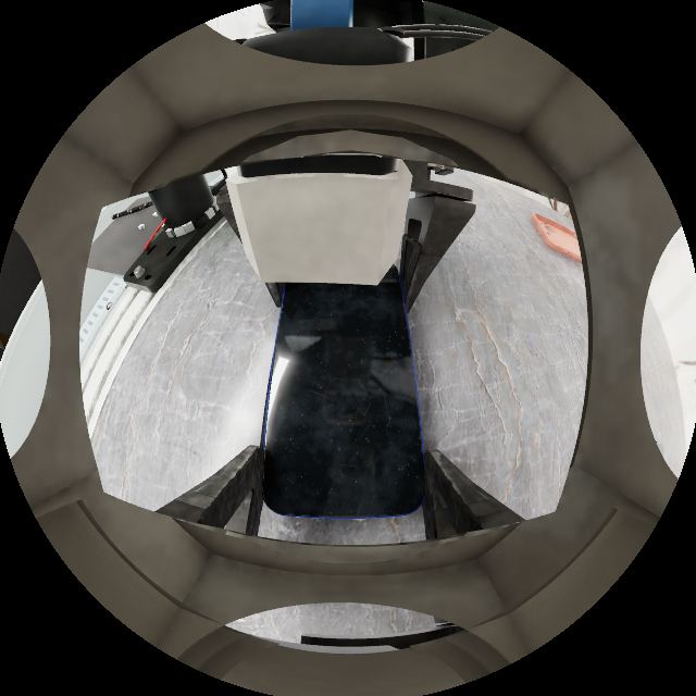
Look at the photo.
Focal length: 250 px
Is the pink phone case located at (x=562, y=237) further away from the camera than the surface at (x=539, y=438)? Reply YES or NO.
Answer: YES
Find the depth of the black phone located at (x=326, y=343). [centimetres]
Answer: 12.4 centimetres
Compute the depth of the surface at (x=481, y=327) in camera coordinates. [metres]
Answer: 0.156 metres
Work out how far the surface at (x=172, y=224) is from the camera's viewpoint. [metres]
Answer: 0.183 metres
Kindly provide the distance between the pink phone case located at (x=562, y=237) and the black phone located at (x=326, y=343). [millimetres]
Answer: 367 millimetres
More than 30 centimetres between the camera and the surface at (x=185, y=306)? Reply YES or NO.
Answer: NO
